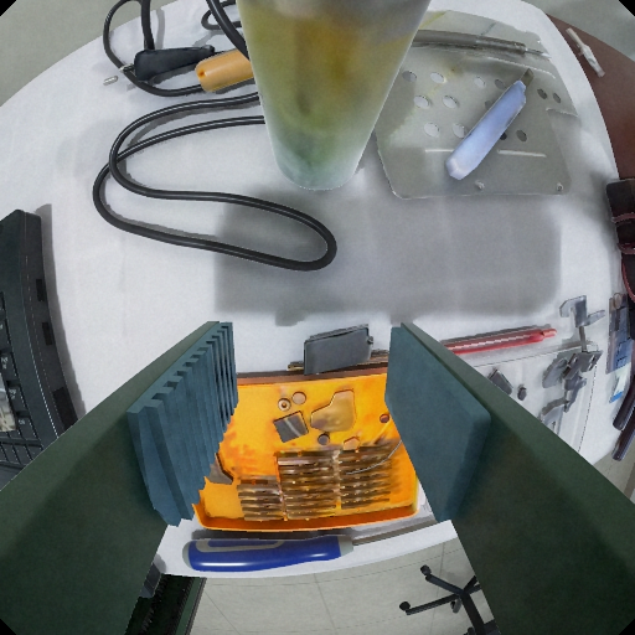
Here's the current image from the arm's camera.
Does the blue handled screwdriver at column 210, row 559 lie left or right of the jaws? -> left
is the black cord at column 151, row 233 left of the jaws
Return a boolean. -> true
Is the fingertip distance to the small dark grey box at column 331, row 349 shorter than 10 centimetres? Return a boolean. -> true
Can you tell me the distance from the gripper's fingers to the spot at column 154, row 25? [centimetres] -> approx. 23.4 centimetres
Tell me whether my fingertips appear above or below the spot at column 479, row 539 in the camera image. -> above
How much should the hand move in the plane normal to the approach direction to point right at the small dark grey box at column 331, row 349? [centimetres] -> right 0.9 centimetres and down 1.2 centimetres
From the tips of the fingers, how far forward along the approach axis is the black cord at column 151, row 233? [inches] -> approx. 1.9 inches
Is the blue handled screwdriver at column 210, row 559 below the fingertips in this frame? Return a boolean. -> true
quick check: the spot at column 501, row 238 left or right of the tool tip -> right
